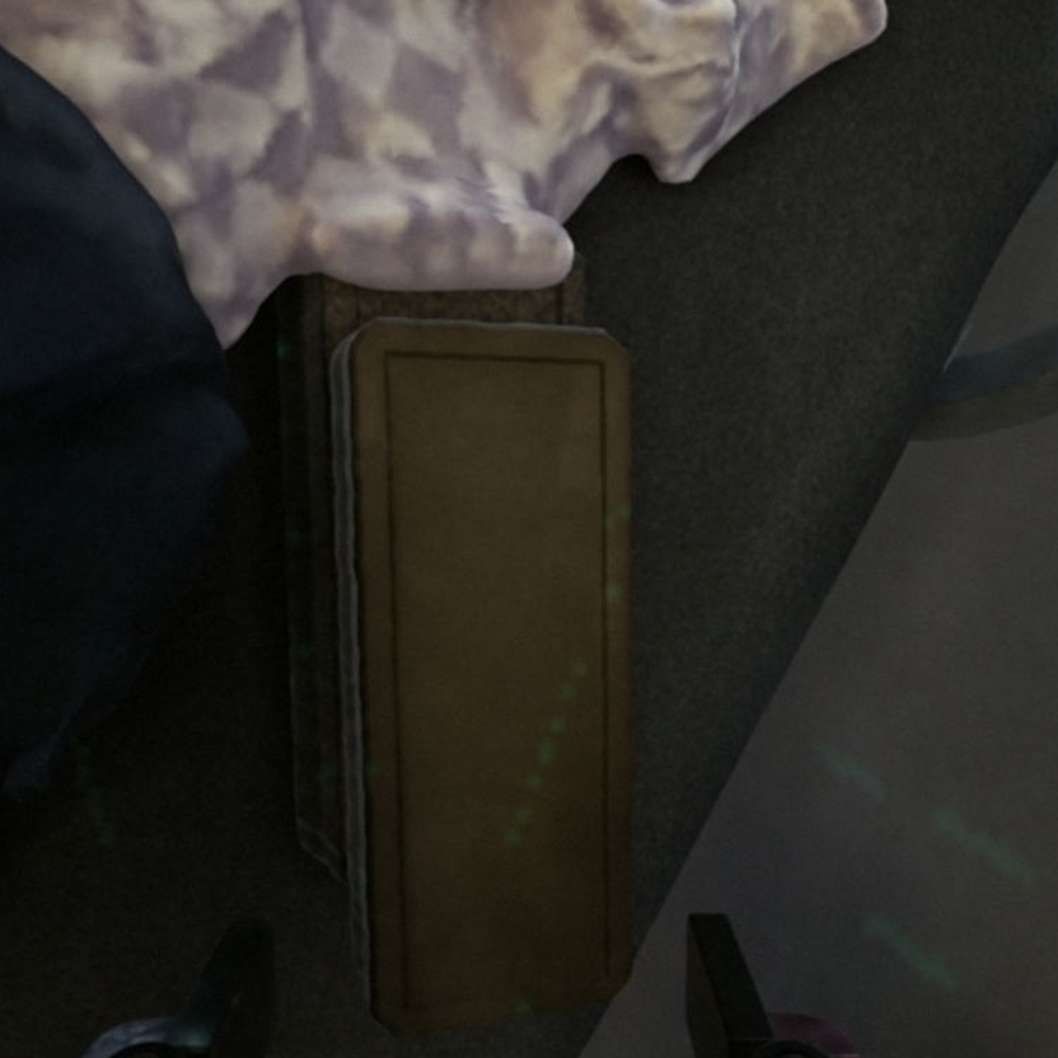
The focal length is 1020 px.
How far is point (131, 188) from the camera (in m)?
0.17
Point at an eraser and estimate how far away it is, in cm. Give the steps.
Location: (526, 802)
Edge pixels: (482, 322), (482, 1025)
Size in pixels = 1025 - 322 = 703 px
Actual size: about 12.6 cm
Distance from the camera = focal length * actual size / size in pixels = 1020 * 12.6 / 703 = 18.3 cm
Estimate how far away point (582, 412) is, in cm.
18.2
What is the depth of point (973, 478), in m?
0.51
